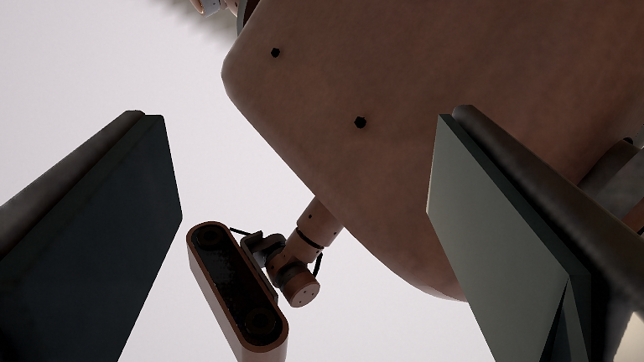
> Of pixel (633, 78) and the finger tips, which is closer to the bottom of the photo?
the finger tips
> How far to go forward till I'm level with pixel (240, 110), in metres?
about 0.28 metres
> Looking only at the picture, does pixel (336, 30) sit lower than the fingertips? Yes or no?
no
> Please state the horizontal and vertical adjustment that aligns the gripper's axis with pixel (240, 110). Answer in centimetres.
left: 6 centimetres, then down: 8 centimetres
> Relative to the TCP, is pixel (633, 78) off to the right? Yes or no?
yes
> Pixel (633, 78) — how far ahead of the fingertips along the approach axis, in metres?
about 0.15 metres
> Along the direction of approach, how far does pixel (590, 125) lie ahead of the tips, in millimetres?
about 133 millimetres
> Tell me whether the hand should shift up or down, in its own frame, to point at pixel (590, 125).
down
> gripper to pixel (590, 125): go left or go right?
right
